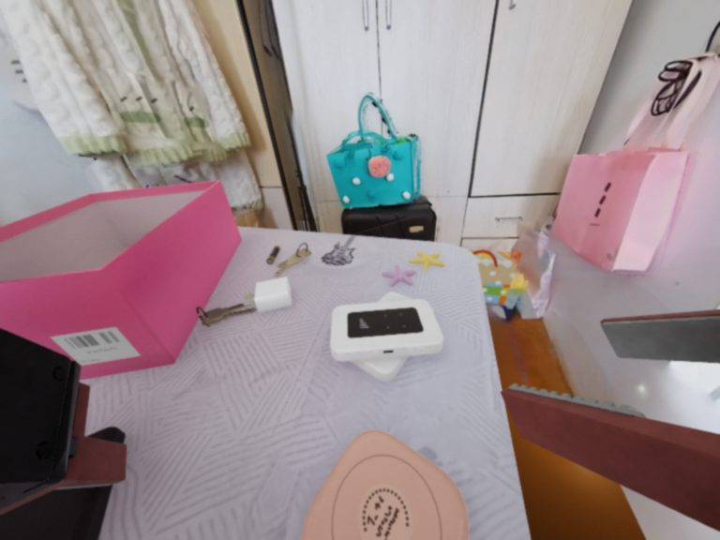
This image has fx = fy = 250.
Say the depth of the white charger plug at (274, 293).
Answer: About 280 mm
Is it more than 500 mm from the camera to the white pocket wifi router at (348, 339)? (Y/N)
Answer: N
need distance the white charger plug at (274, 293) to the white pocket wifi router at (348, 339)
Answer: About 118 mm
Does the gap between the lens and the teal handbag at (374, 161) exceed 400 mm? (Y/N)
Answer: Y
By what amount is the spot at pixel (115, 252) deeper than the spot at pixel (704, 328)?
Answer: About 312 mm
